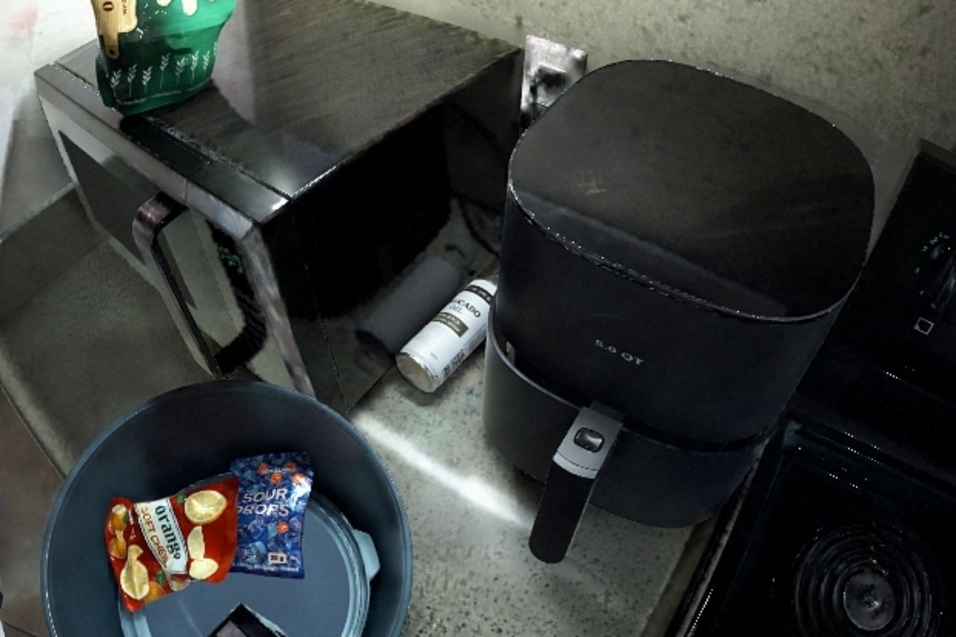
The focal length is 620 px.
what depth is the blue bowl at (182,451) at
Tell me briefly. Around 17.8 inches.
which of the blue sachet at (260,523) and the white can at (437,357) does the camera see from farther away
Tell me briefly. I think the white can.
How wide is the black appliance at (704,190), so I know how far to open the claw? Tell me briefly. Probably around 8.9 inches.
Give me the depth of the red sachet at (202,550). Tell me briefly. Roughly 15.7 inches from the viewpoint.
